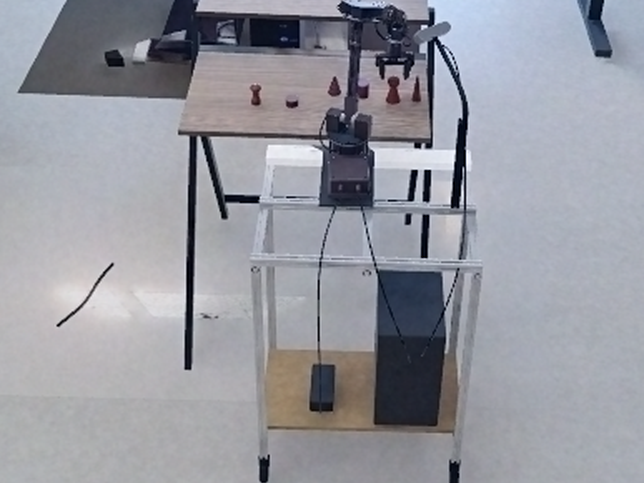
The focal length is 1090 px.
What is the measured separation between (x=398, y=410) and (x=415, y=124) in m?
0.72

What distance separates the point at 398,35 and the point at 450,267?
0.70 m

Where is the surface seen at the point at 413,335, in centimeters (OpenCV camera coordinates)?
(21.1, 21.7, 250.2)

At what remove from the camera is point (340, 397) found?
2.76 meters

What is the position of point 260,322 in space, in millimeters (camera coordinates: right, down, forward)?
(-137, 181, 2450)

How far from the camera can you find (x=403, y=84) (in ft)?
9.61

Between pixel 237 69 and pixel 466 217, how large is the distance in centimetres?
83.8

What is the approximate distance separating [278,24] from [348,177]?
1.79 m

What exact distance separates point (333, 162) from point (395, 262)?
328 millimetres

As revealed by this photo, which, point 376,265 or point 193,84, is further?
point 193,84

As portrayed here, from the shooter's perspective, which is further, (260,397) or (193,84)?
(193,84)

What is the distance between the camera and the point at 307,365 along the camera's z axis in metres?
2.85

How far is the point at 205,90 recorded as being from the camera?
2.89 m

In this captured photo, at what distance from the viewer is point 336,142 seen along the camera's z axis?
254.0 centimetres

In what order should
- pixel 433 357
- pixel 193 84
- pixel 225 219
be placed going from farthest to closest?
pixel 225 219 > pixel 193 84 > pixel 433 357

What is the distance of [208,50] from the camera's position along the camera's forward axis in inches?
120.34

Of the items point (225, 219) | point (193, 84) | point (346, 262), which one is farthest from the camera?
point (225, 219)

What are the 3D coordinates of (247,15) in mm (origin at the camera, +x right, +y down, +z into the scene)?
(-201, -609, 2973)

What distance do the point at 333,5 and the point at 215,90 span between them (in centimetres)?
42.0

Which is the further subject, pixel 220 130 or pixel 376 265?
pixel 220 130

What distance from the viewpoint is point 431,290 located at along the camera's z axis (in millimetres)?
2629

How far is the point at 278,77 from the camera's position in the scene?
2.95 m

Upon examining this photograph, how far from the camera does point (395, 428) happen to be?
8.780 ft
